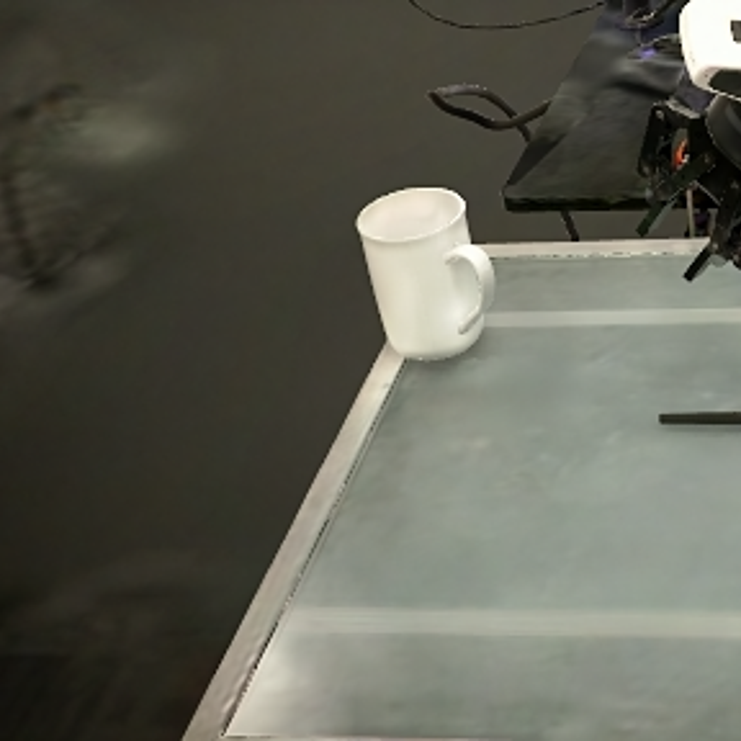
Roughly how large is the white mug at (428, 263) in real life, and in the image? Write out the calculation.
Actual size ≈ 14.6 cm
Opposite edges: (410, 188), (452, 357)
Size in the image = √((452 - 410)² + (357 - 188)²) = 174 px
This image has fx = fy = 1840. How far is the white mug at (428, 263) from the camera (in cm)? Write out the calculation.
Depth = focal length × actual size / size in the image = 1840 × 14.6 / 174 = 154.4 cm
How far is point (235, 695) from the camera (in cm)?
121.9
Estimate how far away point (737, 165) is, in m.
1.276
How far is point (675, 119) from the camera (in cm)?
128.9
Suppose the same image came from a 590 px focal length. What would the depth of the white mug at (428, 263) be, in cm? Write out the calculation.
Depth = focal length × actual size / size in the image = 590 × 14.6 / 174 = 49.5 cm
